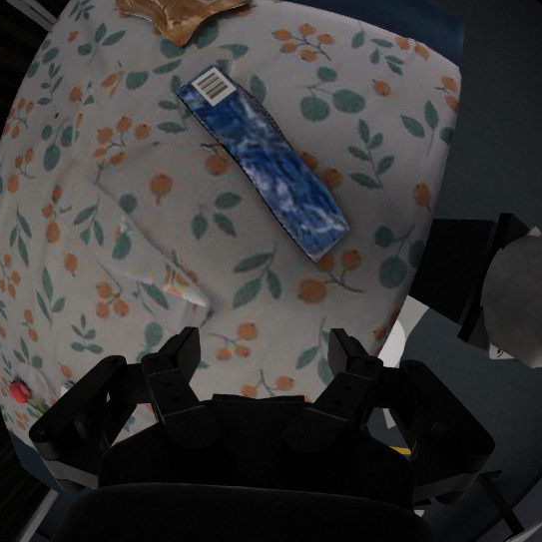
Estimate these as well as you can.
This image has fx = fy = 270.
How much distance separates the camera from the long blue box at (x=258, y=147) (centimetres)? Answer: 22.4 centimeters.
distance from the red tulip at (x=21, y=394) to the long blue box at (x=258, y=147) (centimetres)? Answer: 51.9 centimeters.
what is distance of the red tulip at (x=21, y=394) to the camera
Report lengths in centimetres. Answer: 27.9 centimeters.
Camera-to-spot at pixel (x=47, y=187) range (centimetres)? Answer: 24.8 centimeters.
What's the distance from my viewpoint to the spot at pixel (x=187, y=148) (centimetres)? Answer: 24.4 centimeters.
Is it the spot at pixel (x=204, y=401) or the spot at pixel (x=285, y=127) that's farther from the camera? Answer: The spot at pixel (x=285, y=127).
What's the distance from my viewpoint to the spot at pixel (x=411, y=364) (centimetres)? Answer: 9.3 centimeters.
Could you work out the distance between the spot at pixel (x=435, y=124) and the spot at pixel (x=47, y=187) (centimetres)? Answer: 47.1 centimeters.
